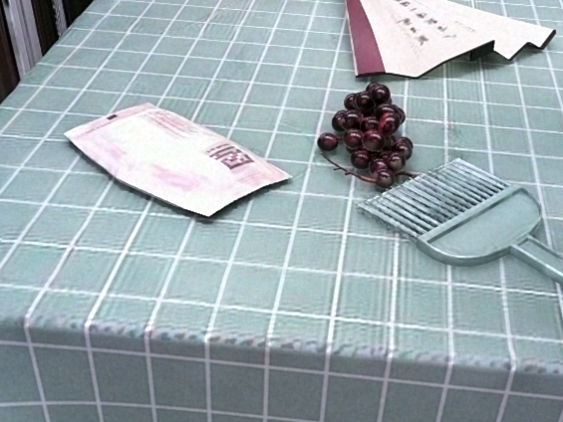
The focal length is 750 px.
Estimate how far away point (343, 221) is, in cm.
57.5
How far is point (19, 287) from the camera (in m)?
0.500
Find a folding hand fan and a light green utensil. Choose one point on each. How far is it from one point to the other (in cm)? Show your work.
Folding hand fan: pixel (381, 22), depth ≈ 85.2 cm
Light green utensil: pixel (472, 246), depth ≈ 54.9 cm
Difference across the image ≈ 27.3 cm
Depth difference = 85.2 - 54.9 = 30.3 cm
Distance = sqrt(difference across the image^2 + depth difference^2) = sqrt(27.3^2 + 30.3^2) = 40.8 cm
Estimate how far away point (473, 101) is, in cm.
74.1
